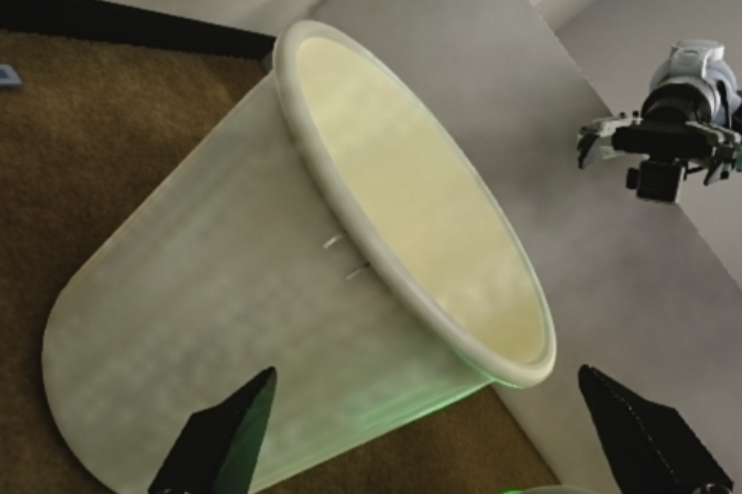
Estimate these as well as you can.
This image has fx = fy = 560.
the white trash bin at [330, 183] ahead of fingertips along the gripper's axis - 63mm.
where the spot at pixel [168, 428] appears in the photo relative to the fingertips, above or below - Below.
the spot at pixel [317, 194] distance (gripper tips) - 97mm.
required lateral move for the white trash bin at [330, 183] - Left.
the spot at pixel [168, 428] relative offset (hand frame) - 139mm left, 105mm down, 101mm forward.
